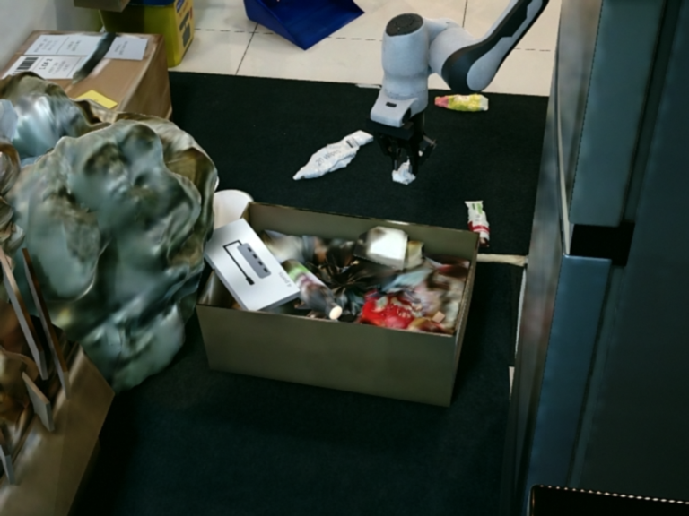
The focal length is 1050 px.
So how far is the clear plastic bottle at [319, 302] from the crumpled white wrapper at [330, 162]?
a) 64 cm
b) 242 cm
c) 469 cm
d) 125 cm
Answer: a)
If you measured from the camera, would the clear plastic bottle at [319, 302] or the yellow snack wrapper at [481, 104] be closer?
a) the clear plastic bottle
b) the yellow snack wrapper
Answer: a)
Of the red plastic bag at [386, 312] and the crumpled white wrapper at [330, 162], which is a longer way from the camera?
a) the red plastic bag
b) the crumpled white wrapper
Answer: b)
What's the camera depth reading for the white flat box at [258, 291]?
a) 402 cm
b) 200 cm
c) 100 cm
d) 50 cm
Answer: b)
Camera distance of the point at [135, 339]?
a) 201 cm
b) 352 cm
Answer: a)
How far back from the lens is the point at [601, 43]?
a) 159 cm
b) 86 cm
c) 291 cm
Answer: b)
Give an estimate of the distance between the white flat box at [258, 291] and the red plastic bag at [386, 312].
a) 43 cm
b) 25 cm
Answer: b)
